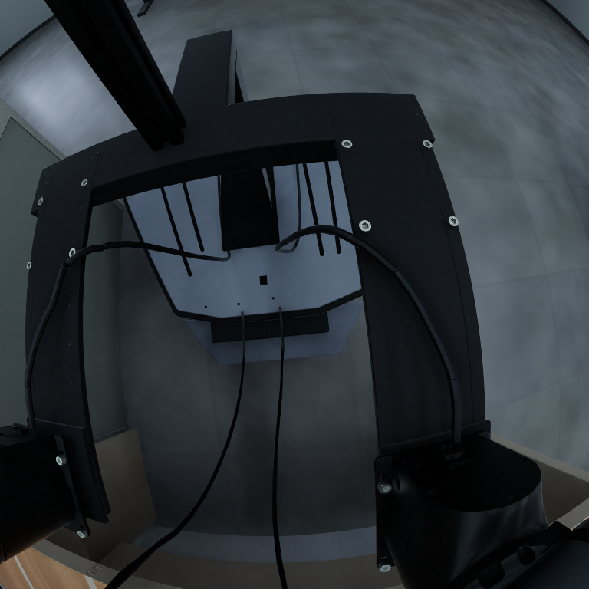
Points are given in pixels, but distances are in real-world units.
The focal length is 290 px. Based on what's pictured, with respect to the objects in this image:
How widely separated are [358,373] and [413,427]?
2.403ft

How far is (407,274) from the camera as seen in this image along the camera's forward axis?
0.602ft

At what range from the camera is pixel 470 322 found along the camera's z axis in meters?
0.175

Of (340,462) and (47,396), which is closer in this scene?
(47,396)

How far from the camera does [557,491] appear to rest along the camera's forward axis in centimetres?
24.3

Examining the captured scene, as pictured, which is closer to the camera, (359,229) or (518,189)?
(359,229)

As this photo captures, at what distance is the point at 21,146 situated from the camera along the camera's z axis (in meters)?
0.441

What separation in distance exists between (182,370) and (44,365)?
0.753 m

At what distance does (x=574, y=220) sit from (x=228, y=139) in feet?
5.299

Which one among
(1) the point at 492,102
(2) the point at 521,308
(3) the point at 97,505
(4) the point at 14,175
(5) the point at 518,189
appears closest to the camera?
(3) the point at 97,505

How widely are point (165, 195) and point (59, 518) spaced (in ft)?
2.382

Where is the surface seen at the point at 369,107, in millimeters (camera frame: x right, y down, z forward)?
(65, -162, 210)

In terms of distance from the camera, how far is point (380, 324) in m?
0.178

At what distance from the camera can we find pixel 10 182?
16.89 inches

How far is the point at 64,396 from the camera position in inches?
7.02

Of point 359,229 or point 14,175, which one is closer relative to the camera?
point 359,229

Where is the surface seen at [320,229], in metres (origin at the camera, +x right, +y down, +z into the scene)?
(0.019, -0.047, 0.207)

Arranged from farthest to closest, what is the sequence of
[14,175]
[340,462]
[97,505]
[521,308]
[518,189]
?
[518,189]
[521,308]
[340,462]
[14,175]
[97,505]

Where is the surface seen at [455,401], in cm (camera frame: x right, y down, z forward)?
(9.1, 6.0, 13.9)

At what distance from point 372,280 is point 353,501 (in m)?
0.943

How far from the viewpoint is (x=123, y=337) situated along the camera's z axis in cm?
92.5

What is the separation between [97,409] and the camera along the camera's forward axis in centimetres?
72.1

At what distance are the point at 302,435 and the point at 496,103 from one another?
1.832m
